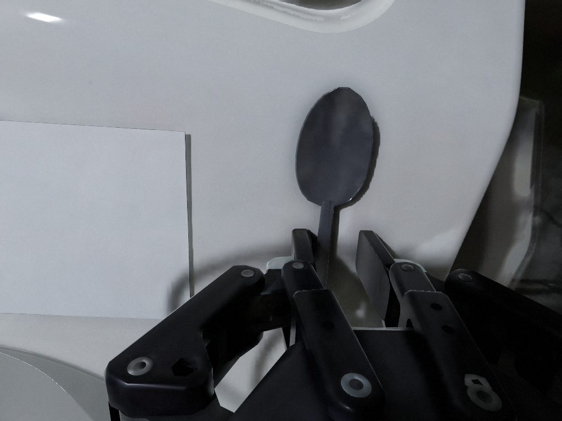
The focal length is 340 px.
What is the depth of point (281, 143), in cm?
15.3
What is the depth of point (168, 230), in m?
0.163
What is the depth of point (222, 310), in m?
0.099
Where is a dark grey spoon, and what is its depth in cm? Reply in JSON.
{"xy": [346, 115], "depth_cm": 14.1}
